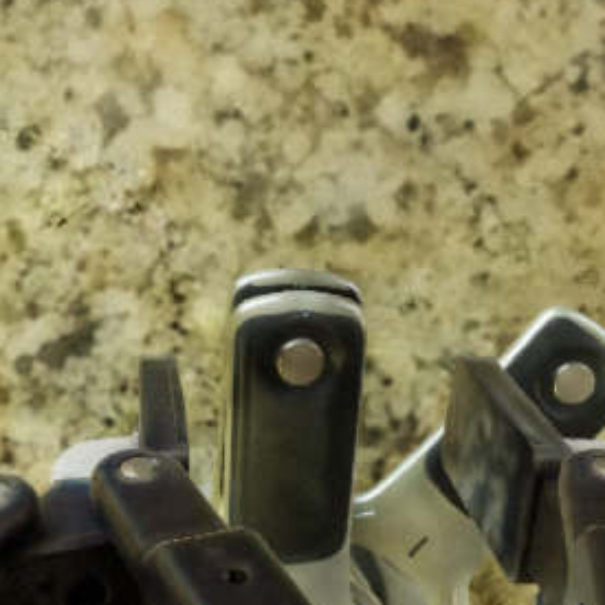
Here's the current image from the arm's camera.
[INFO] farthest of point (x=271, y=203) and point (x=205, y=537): Point (x=271, y=203).
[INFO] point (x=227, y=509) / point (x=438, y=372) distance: 8.5 cm.
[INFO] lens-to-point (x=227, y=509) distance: 18.0 cm.
